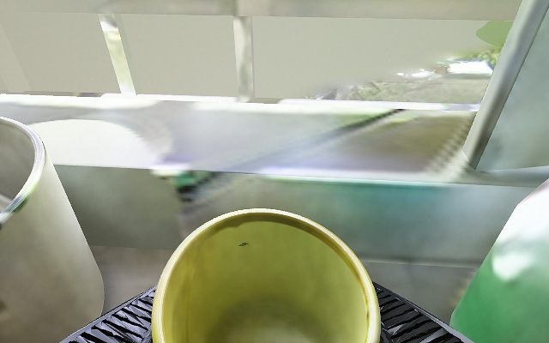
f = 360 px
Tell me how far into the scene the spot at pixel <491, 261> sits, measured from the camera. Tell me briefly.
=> The range from the camera to the spot at pixel <491, 261> is 128mm.
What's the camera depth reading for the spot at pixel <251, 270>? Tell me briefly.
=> In camera coordinates, the spot at pixel <251, 270> has a depth of 147mm.
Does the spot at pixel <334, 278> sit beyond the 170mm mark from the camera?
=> No.
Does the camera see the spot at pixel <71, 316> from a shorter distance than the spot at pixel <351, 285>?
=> No.
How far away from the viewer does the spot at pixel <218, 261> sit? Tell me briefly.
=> From the lens, the spot at pixel <218, 261> is about 136mm away.
